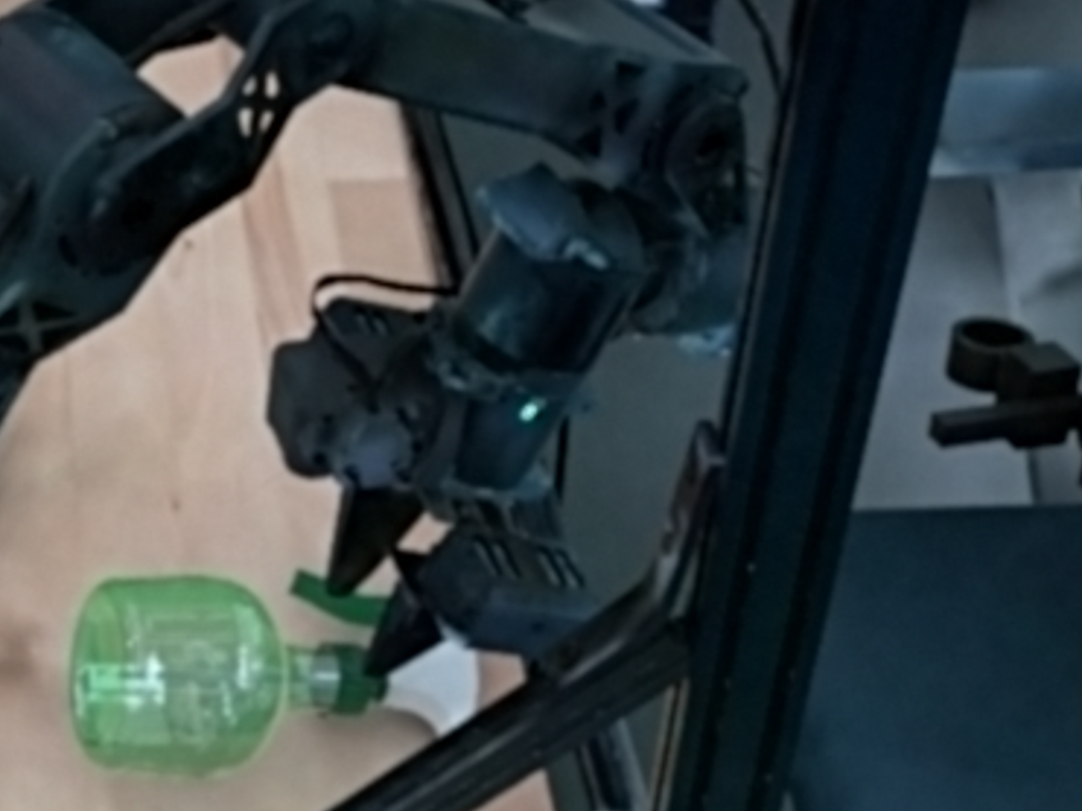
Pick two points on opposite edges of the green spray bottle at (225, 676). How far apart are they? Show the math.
Physical span ~ 17.1 cm
Endpoints: (67, 676), (477, 676)
Span in pixels = 477 - 67 = 410 px
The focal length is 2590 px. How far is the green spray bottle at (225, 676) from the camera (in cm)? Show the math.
Distance from the camera = focal length * physical span / span in pixels = 2590 * 17.1 / 410 = 108.0 cm
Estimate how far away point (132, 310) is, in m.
1.277
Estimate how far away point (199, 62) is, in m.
1.448
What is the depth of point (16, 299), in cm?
73.6
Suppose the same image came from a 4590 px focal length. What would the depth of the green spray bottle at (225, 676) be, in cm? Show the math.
Distance from the camera = focal length * physical span / span in pixels = 4590 * 17.1 / 410 = 191.4 cm
